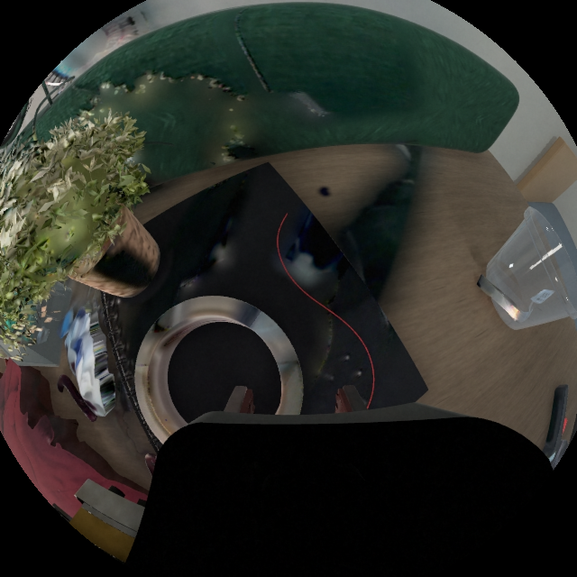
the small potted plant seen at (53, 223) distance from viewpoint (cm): 4.7
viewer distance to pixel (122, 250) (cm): 10.3
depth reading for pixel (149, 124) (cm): 11.8
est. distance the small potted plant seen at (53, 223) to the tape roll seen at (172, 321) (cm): 8.3
